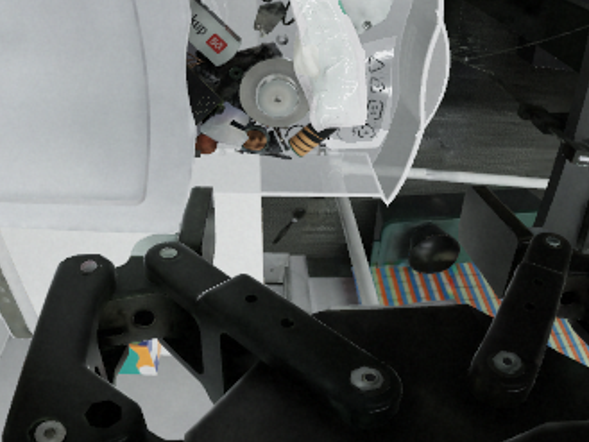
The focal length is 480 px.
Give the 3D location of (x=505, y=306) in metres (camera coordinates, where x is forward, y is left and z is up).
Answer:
(0.089, -0.042, -0.018)

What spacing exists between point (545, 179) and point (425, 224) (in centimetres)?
49.9

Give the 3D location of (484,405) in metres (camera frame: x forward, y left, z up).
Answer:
(0.075, -0.033, -0.032)

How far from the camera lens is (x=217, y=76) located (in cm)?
26.8

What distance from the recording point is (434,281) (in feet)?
4.474

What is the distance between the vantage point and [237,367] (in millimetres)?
100

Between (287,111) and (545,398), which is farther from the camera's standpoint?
(287,111)

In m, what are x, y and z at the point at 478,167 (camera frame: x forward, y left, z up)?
(1.418, -0.574, 0.156)

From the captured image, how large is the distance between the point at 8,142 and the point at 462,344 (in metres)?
0.237

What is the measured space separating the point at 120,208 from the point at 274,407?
0.655 feet

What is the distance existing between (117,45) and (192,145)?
6.1 centimetres

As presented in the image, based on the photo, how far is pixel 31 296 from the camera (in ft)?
1.754

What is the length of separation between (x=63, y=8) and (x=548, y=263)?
0.694 ft

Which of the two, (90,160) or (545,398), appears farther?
(90,160)

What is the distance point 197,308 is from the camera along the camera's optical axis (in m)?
0.094

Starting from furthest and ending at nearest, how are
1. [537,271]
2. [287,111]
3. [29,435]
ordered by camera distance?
[287,111] → [537,271] → [29,435]

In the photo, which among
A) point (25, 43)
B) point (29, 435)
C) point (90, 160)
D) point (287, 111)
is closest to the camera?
point (29, 435)

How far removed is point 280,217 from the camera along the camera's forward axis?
1476 millimetres

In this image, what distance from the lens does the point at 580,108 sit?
0.490 metres

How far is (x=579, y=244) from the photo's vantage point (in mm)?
611

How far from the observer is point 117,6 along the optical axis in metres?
0.186

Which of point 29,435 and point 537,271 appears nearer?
point 29,435

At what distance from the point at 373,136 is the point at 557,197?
1.314 ft
